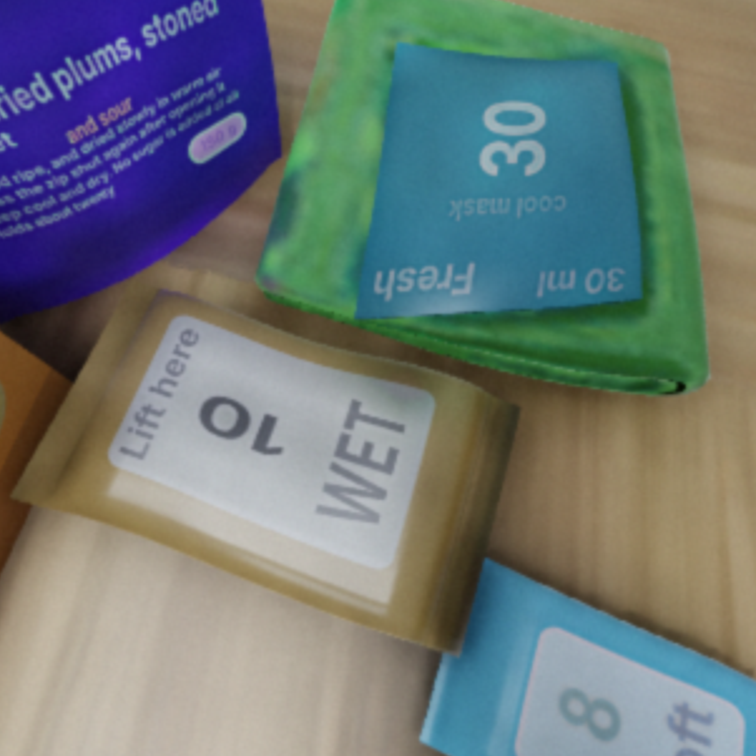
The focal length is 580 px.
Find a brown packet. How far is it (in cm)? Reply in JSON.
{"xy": [247, 418], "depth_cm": 15.8}
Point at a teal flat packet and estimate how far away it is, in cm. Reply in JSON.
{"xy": [458, 187], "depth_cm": 19.0}
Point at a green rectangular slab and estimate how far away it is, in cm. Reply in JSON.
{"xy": [641, 357], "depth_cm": 17.8}
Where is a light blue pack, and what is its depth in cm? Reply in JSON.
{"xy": [596, 737], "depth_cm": 14.6}
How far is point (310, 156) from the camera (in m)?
0.200
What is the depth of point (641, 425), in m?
0.198
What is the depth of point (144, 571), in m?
0.170
